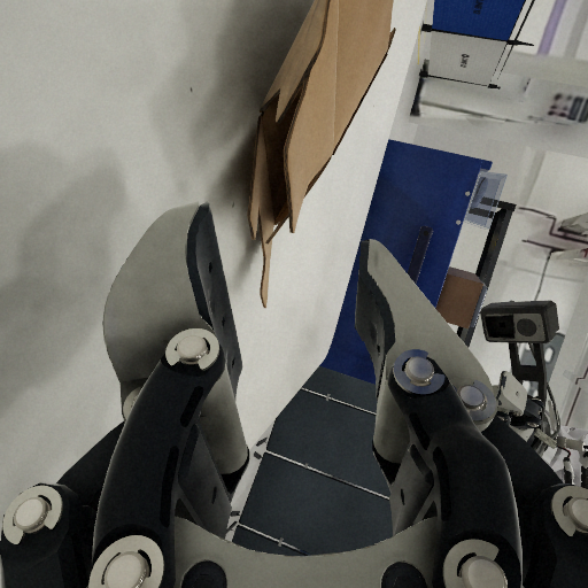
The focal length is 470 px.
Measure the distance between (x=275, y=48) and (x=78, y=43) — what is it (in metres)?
0.125

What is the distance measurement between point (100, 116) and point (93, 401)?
0.286 ft

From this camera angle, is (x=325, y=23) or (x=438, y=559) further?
(x=325, y=23)

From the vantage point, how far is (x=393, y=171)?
79.9 cm

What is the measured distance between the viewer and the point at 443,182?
0.780 m

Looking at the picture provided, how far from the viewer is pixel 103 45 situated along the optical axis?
113 millimetres

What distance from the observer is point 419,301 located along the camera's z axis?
103 mm

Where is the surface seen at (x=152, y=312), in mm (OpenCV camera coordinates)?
(-25, 3, 83)

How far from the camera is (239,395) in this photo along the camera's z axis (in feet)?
1.050

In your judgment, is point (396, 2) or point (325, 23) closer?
point (325, 23)

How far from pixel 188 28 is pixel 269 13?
0.066 metres

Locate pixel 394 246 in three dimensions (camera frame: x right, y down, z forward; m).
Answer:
(0.174, -0.082, 0.815)

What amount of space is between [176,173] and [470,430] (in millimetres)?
127

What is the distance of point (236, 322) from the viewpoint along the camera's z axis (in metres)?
0.268

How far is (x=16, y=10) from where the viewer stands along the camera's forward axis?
8.9 cm

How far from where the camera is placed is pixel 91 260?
0.428 feet

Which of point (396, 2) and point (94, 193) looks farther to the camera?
point (396, 2)
